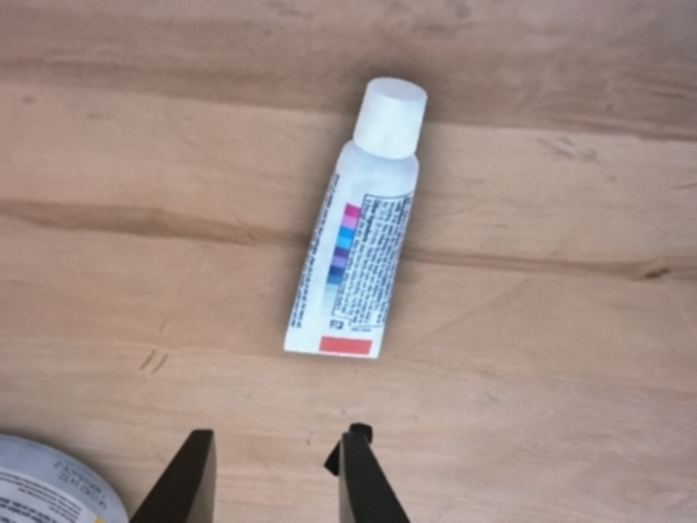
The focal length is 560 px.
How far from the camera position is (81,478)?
0.24 meters

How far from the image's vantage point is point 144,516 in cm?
8.8

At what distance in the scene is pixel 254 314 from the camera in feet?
0.66

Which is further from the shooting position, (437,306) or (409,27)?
(437,306)

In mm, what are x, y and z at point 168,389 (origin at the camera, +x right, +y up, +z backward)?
(-72, -51, -221)

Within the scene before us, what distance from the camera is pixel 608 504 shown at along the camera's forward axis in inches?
10.10

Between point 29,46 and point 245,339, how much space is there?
11.6 centimetres

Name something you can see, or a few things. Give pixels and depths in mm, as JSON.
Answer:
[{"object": "white toothpaste tube", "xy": [352, 287], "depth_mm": 178}]

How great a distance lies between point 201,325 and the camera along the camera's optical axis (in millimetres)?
203

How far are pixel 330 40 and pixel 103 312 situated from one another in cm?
12.6

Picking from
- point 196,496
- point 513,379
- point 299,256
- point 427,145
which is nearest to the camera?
point 196,496

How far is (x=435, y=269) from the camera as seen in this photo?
19.0 cm

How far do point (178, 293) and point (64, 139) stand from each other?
0.06m

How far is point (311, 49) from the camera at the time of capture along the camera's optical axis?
15.2 centimetres

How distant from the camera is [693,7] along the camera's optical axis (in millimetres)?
147

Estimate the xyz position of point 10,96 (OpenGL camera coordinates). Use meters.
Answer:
(-0.099, 0.048, -0.158)

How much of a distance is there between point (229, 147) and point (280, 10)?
0.136ft
